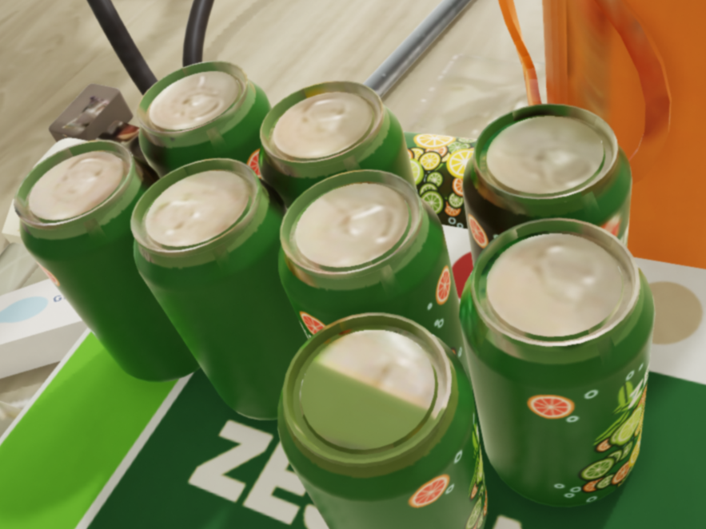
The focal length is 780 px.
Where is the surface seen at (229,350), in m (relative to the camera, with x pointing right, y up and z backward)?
(-0.053, -0.037, -0.333)

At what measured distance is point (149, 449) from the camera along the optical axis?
1.271ft

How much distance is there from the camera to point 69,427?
41.1 centimetres

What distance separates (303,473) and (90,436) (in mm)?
198

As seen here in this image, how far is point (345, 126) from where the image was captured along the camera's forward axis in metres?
0.33

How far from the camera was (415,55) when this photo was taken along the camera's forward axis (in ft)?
2.00

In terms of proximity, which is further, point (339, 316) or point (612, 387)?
point (339, 316)

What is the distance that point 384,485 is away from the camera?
0.23m

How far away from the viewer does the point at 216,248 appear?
0.985 feet

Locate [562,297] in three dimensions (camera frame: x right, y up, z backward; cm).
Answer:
(6.8, -1.1, -25.1)

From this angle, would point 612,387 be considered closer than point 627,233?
Yes

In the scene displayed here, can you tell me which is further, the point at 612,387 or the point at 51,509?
the point at 51,509

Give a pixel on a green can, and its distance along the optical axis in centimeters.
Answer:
(397, 399), 24.4 centimeters

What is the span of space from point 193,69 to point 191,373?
6.13 inches

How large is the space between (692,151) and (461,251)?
0.12 metres

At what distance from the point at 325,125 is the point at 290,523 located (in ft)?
0.57

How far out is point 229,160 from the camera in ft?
1.08

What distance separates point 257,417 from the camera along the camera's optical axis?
1.224 ft
